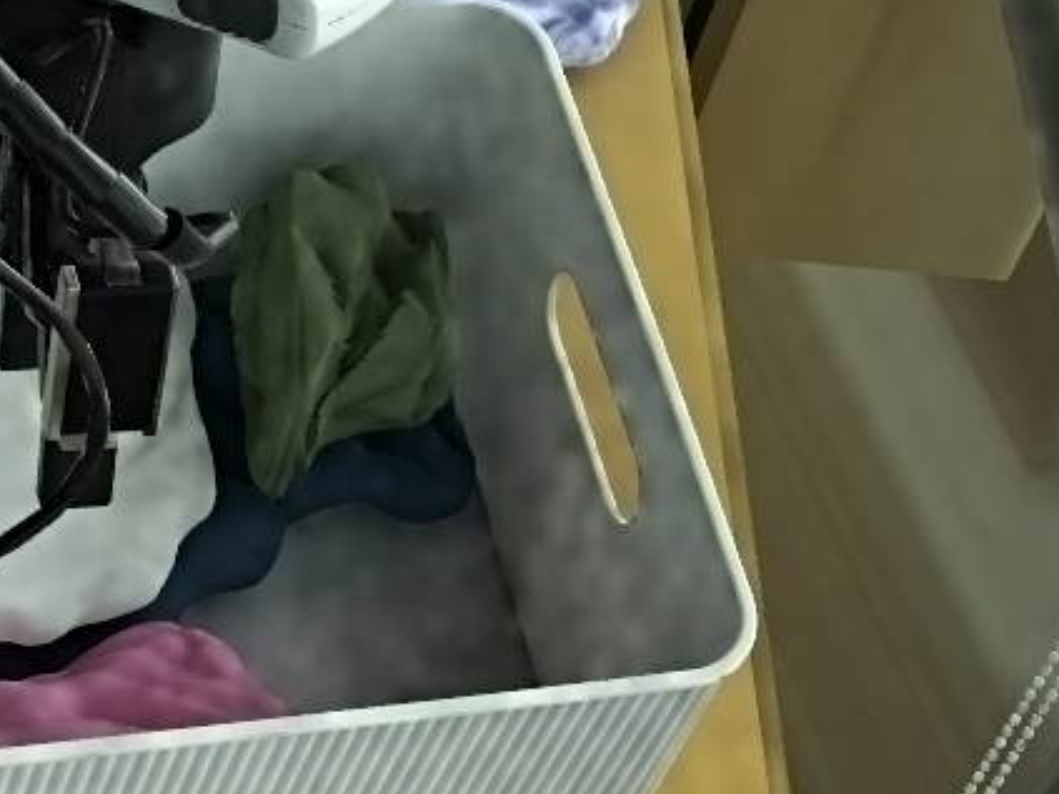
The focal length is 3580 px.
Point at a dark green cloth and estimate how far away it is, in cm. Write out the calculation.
Location: (356, 294)
Edge pixels: (328, 166), (357, 433)
Size in pixels = sqrt((357 - 328)^2 + (433 - 166)^2) = 269 px
Physical size ≈ 9.6 cm
Distance from the camera = focal length * physical size / size in pixels = 3580 * 9.6 / 269 = 127.8 cm
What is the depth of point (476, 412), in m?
1.34
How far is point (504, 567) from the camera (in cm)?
131.4
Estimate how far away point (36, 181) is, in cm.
102.3
